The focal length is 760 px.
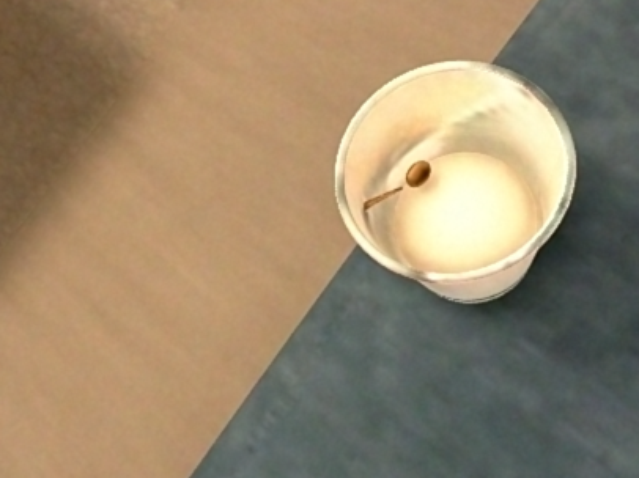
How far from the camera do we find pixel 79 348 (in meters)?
1.222

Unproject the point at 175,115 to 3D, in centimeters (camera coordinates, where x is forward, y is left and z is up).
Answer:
(128.7, 24.9, 21.4)

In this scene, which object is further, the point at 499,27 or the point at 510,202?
the point at 499,27

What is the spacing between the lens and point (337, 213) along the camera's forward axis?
1.151 metres

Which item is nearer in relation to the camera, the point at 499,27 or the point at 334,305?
the point at 334,305

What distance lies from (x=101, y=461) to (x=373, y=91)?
2.332 ft

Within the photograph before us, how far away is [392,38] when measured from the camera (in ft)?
3.943

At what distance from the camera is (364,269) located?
13.11 inches

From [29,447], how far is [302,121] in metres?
0.683

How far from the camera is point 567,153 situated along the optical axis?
236 mm

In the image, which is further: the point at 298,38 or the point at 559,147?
the point at 298,38

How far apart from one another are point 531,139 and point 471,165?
25 millimetres

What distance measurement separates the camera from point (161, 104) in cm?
130.2

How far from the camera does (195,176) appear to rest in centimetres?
124.2

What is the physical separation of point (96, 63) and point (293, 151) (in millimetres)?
450

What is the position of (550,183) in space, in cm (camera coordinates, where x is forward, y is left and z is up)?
(26.6, -7.9, 2.0)

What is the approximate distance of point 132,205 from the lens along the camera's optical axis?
1.265 m
